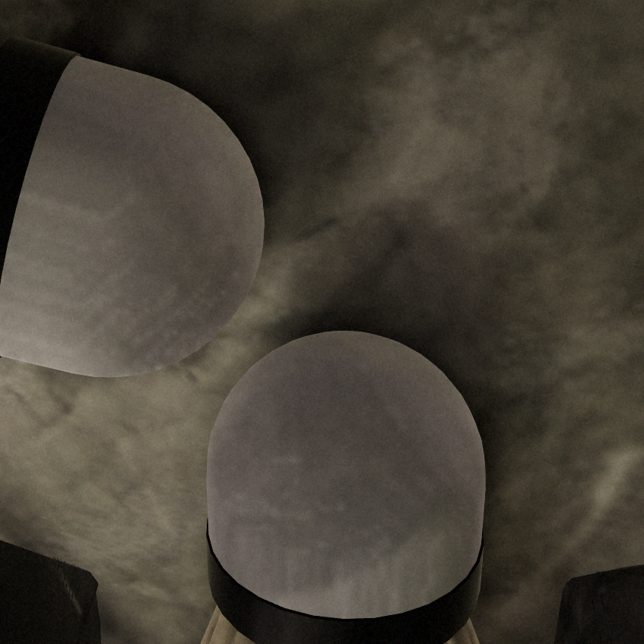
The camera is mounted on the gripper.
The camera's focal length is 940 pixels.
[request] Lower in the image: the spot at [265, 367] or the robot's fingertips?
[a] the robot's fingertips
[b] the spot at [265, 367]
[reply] [a] the robot's fingertips
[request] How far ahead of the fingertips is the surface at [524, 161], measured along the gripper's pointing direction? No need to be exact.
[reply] 2 centimetres
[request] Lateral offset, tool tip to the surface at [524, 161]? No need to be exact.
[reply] 2 centimetres to the right
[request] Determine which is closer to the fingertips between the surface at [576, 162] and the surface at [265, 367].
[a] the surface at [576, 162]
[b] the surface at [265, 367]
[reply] [b] the surface at [265, 367]
